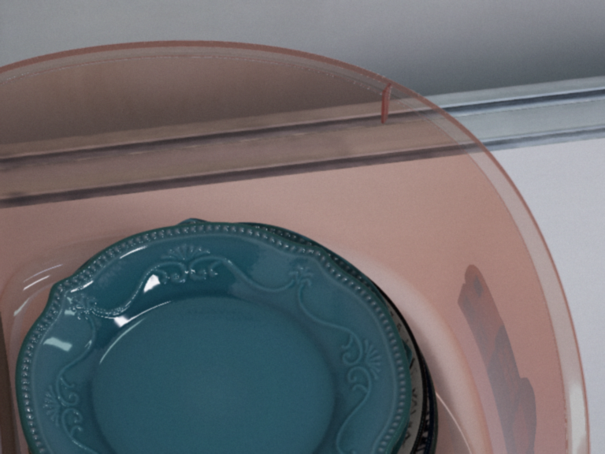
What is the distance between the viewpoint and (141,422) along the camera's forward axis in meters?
1.281

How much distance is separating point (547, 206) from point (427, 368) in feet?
0.520

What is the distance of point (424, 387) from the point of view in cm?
130.6

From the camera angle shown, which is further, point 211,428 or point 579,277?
point 579,277

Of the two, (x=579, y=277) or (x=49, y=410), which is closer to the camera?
(x=49, y=410)

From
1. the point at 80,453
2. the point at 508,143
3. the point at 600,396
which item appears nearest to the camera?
the point at 80,453

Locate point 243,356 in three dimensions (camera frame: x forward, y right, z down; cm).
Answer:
(131.1, -3.3, 7.2)

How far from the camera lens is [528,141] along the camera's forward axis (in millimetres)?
1499

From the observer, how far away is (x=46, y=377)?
4.201ft

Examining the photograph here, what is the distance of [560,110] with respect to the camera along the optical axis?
150.5cm

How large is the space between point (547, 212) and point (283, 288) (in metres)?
0.196

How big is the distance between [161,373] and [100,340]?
3.9 centimetres

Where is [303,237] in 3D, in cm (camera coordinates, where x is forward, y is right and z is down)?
(134.9, 0.1, 0.6)

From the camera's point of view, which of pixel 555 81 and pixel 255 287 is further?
pixel 555 81

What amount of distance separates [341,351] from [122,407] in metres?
0.125

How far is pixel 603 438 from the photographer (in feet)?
4.427

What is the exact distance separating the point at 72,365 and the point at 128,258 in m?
0.075

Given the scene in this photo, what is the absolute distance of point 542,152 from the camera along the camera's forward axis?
1463mm

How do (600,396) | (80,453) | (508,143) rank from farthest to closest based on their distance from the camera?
(508,143) > (600,396) > (80,453)

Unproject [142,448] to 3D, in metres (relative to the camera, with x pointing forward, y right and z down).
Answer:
(1.271, -0.086, 0.119)

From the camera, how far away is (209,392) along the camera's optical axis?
4.249ft

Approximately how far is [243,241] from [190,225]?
32 millimetres

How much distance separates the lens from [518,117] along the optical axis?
59.06 inches
